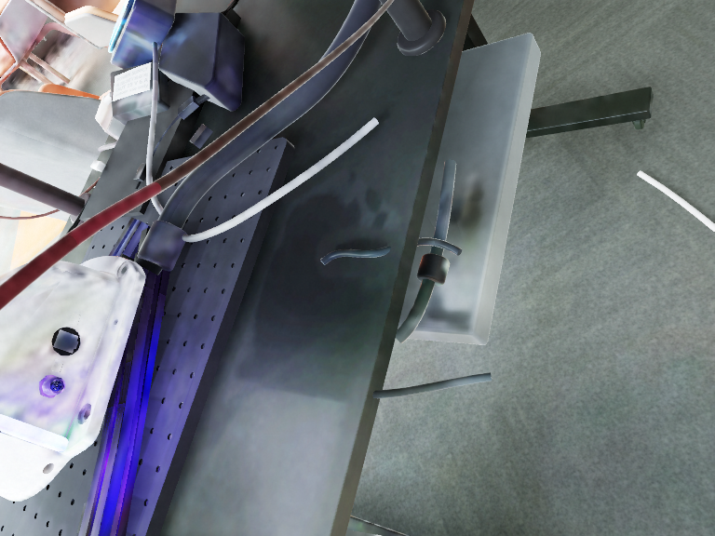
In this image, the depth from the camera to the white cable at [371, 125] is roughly 18.3 inches.
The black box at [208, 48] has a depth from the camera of 25.7 inches.
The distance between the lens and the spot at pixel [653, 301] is 39.9 inches.
